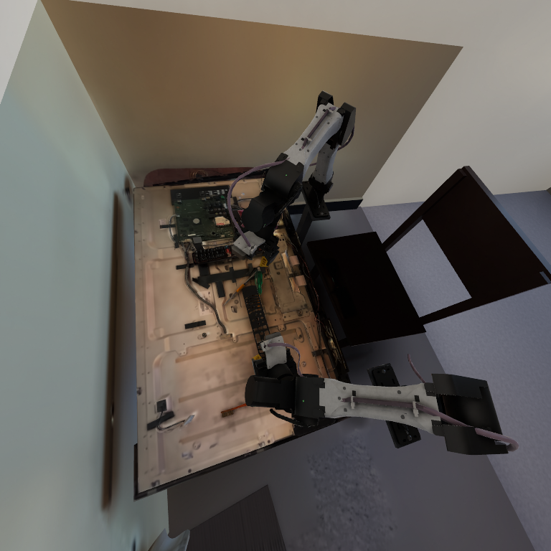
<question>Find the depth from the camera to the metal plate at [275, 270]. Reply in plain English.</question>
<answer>In this image, the depth of the metal plate at [275, 270] is roughly 82.8cm.</answer>
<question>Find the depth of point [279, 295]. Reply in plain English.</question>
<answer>In this image, the depth of point [279, 295] is roughly 78.8cm.</answer>
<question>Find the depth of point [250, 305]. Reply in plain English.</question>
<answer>In this image, the depth of point [250, 305] is roughly 72.4cm.</answer>
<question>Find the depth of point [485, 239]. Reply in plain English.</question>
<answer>In this image, the depth of point [485, 239] is roughly 76.8cm.</answer>
